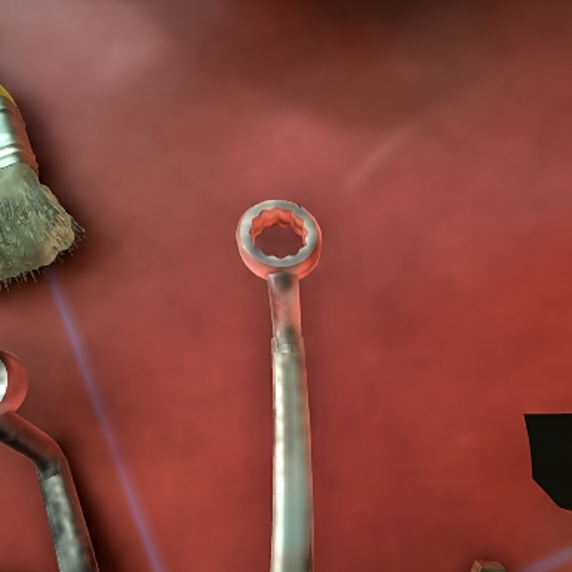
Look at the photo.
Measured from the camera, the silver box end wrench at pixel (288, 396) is four inches away.
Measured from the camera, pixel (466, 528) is four inches away.
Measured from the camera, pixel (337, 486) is five inches away.
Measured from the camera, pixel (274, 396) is four inches away.
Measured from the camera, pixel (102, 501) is five inches away.
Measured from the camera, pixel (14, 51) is six inches away.
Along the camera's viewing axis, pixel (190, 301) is five inches out.
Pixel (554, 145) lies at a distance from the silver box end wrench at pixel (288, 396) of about five inches.
